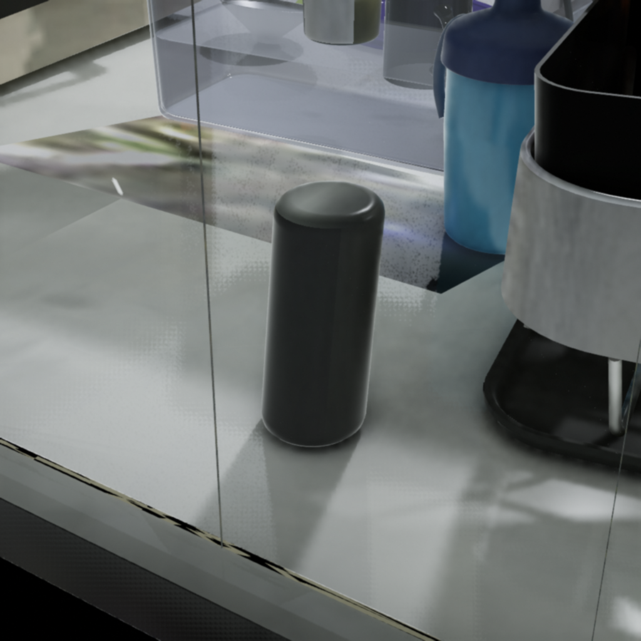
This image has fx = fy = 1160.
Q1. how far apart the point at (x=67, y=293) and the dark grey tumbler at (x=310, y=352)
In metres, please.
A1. 0.207 m.

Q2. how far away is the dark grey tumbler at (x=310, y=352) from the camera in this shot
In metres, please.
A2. 0.488 m.

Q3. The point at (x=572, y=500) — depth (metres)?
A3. 0.486 m.

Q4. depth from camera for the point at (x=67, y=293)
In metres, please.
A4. 0.642 m.

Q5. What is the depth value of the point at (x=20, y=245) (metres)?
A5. 0.694 m.

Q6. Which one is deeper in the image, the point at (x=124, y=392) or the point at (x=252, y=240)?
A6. The point at (x=252, y=240).

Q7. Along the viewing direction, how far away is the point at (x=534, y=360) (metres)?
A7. 0.571 m.

